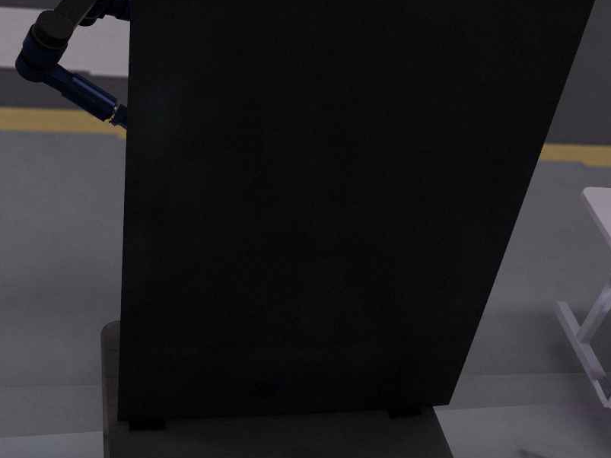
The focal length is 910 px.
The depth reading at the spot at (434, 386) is 7 feet.
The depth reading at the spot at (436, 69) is 5 feet.
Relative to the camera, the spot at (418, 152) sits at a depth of 5 feet.
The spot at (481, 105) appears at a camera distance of 5 feet.
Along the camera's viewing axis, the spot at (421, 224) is 6 feet out.
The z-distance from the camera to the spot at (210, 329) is 6 feet.
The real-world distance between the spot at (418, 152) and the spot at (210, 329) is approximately 2 feet.
